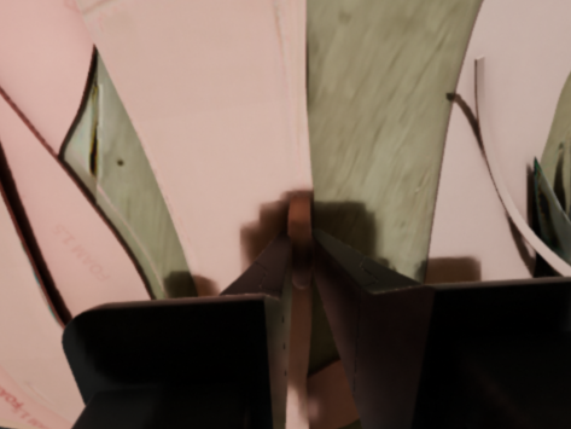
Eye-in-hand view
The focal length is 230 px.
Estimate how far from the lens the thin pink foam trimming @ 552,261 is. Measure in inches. 5.3 in
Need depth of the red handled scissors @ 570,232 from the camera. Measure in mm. 136 mm
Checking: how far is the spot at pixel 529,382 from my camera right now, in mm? 33 mm
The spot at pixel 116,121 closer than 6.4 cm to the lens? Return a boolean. False
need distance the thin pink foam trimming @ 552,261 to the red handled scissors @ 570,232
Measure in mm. 21 mm
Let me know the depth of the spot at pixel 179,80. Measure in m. 0.081 m
